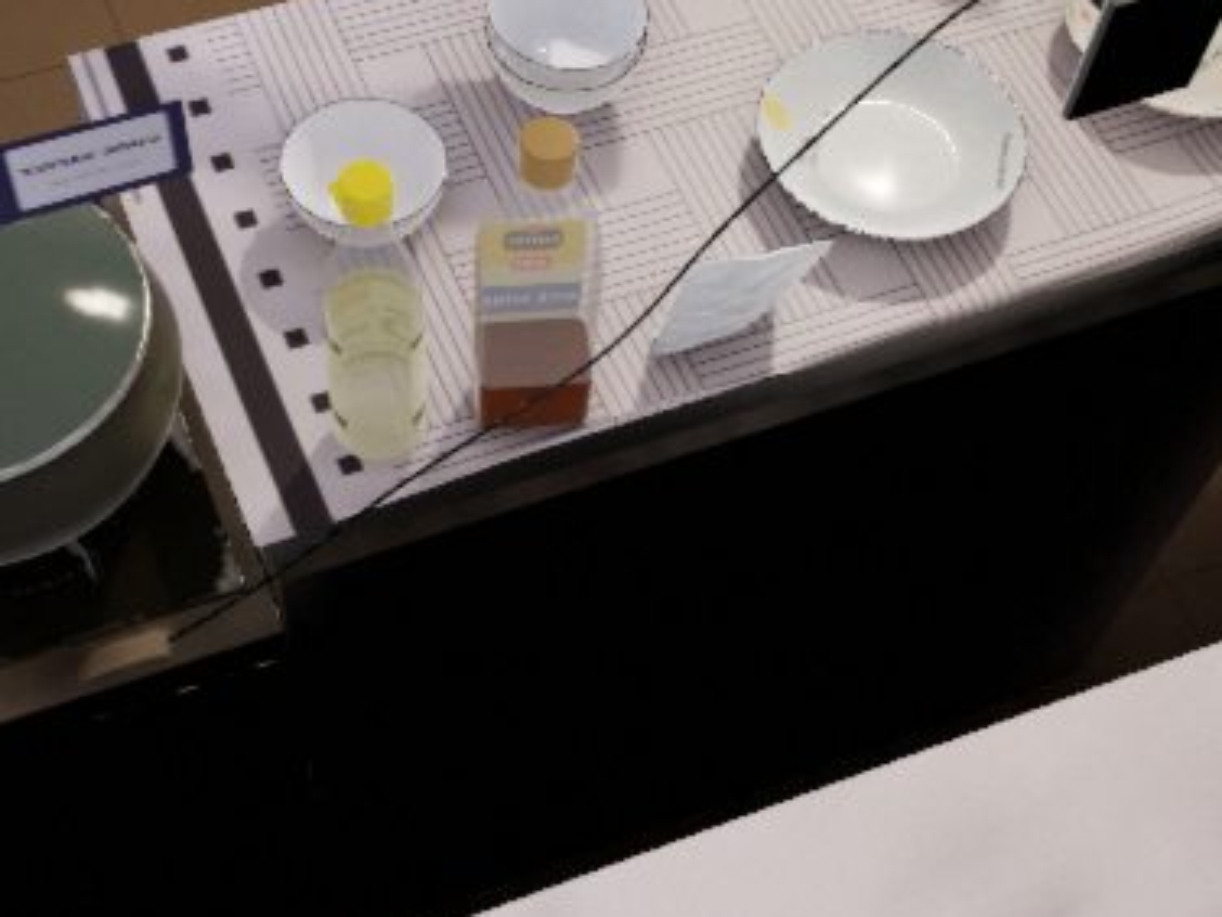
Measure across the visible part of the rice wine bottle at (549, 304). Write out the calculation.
True size: about 7.7 cm
Edges: (475, 303), (600, 306)
Size in pixels = sqrt((600 - 475)^2 + (306 - 303)^2) = 125 px
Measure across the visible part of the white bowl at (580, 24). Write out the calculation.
True size: about 11.6 cm
Edges: (487, 21), (649, 21)
Size in pixels = 649 - 487 = 162 px
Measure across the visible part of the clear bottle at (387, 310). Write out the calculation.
True size: about 6.1 cm
Edges: (322, 310), (425, 310)
Size in pixels = 425 - 322 = 103 px
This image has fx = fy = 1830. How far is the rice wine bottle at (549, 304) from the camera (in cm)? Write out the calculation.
Depth = focal length * true size / size in pixels = 1830 * 7.7 / 125 = 112.7 cm
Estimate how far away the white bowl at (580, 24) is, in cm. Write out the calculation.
Depth = focal length * true size / size in pixels = 1830 * 11.6 / 162 = 131.0 cm
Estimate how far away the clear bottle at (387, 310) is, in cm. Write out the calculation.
Depth = focal length * true size / size in pixels = 1830 * 6.1 / 103 = 108.4 cm
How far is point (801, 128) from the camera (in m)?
1.344
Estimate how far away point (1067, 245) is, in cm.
132.0
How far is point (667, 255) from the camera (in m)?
1.298
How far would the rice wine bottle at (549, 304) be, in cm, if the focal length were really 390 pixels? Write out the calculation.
Depth = focal length * true size / size in pixels = 390 * 7.7 / 125 = 24.0 cm
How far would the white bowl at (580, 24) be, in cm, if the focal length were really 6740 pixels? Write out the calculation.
Depth = focal length * true size / size in pixels = 6740 * 11.6 / 162 = 482.6 cm
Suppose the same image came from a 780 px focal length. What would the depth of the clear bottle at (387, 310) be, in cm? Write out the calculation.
Depth = focal length * true size / size in pixels = 780 * 6.1 / 103 = 46.2 cm
